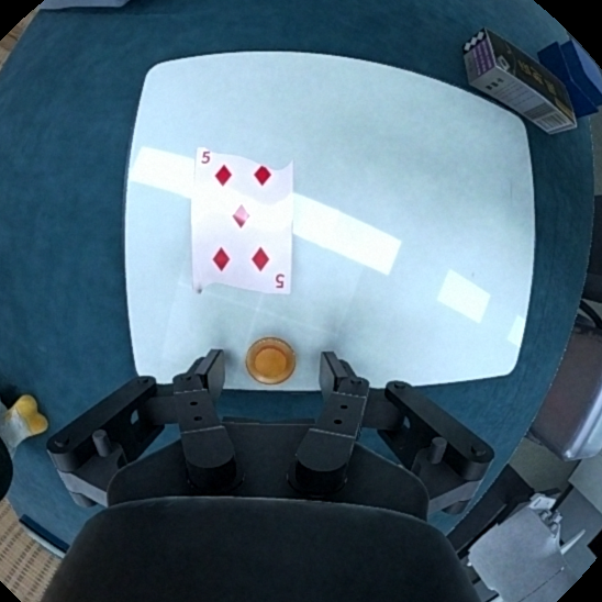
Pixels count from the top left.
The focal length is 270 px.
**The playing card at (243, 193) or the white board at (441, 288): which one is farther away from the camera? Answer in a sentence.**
Checking the playing card at (243, 193) against the white board at (441, 288), the farther from the camera turns out to be the white board.

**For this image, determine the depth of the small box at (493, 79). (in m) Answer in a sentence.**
The small box at (493, 79) lies at roughly 0.120 metres from the camera.

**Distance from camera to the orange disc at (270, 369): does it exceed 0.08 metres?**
yes

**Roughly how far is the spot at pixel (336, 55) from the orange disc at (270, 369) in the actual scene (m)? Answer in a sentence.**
Going straight from the spot at pixel (336, 55) to the orange disc at (270, 369) covers 0.208 metres.

